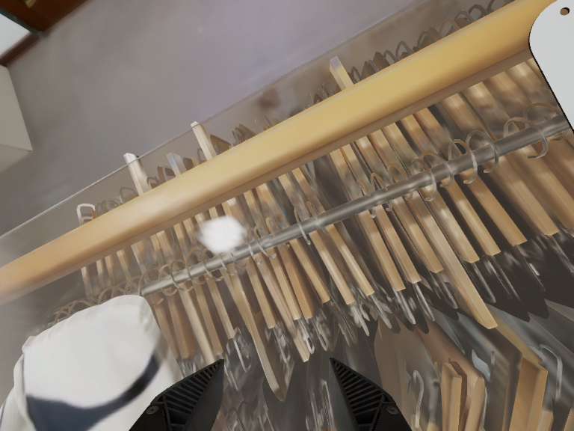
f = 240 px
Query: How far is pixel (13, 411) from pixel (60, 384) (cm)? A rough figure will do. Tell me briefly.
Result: That's roughly 9 cm.
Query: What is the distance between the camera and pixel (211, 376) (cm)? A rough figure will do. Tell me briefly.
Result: Depth: 14 cm.
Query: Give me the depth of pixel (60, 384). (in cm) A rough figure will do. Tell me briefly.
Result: 20 cm, roughly.
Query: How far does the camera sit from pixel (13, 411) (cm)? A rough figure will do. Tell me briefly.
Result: Roughly 23 cm.
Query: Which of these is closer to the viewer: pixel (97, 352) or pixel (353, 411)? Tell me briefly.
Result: Pretty sure it's pixel (353, 411).
